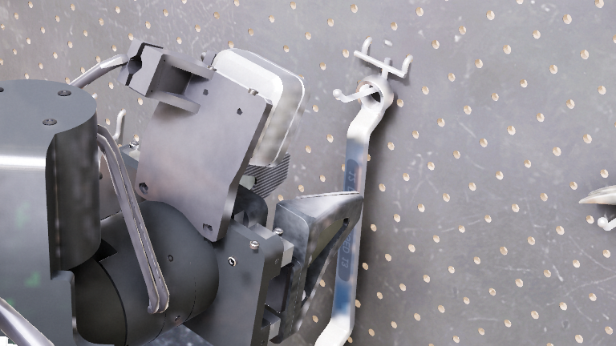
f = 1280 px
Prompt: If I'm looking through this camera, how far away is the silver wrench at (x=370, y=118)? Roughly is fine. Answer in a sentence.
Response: By my estimate, the silver wrench at (x=370, y=118) is 0.65 metres from the camera.

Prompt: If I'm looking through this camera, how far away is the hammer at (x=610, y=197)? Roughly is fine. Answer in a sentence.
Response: By my estimate, the hammer at (x=610, y=197) is 0.57 metres from the camera.

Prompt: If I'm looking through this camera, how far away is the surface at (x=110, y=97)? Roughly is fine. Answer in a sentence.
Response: By my estimate, the surface at (x=110, y=97) is 0.80 metres from the camera.

